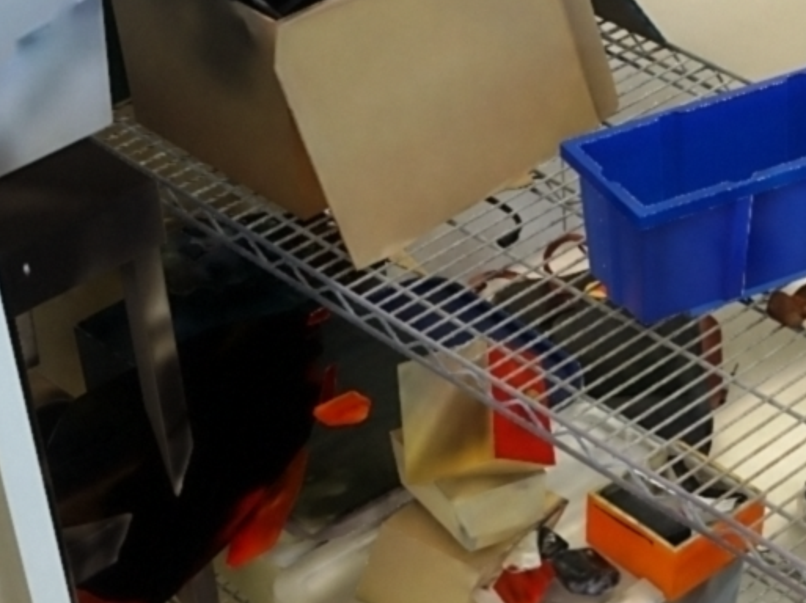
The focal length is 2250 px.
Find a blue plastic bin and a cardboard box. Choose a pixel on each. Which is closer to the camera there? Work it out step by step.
Blue plastic bin: at (671, 223), depth ≈ 187.2 cm
Cardboard box: at (465, 126), depth ≈ 207.9 cm
Comparison: 187.2 < 207.9
Closer to the camera: blue plastic bin
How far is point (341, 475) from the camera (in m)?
2.400
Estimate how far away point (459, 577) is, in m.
2.207
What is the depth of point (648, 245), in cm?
187.4
